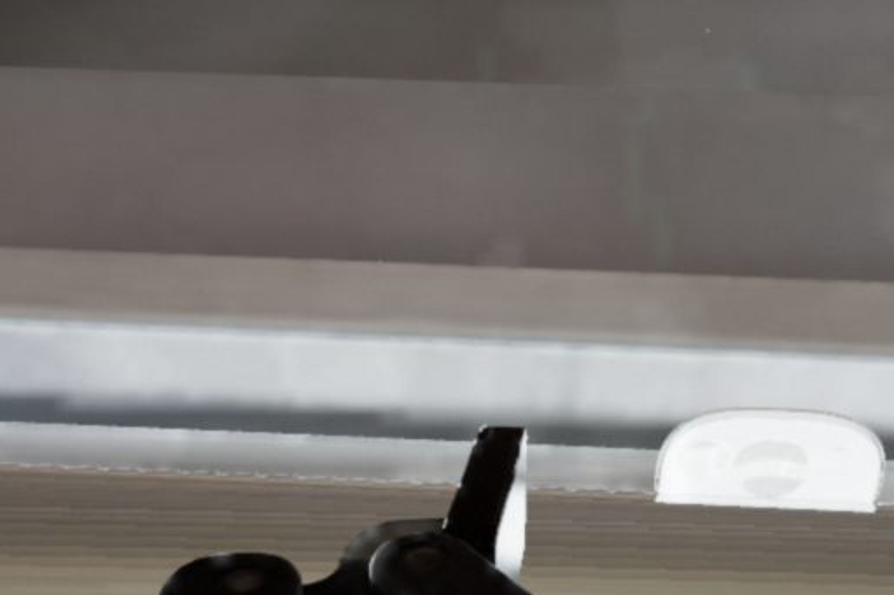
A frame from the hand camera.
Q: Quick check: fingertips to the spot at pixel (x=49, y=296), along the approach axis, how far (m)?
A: The spot at pixel (x=49, y=296): 0.090 m.
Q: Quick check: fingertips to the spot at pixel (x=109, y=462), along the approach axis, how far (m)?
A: The spot at pixel (x=109, y=462): 0.072 m.
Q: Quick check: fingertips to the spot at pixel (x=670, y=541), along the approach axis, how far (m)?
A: The spot at pixel (x=670, y=541): 0.057 m.
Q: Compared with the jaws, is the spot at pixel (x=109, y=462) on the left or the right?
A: I'm going with left.
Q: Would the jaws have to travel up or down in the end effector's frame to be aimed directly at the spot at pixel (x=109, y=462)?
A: To aim directly at the spot at pixel (x=109, y=462), the end effector must shift, in its own frame, down.
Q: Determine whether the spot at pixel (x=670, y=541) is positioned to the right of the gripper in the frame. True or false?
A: false
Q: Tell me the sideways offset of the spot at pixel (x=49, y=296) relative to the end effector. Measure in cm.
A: 17.5 cm to the left to line up with the spot at pixel (x=49, y=296).
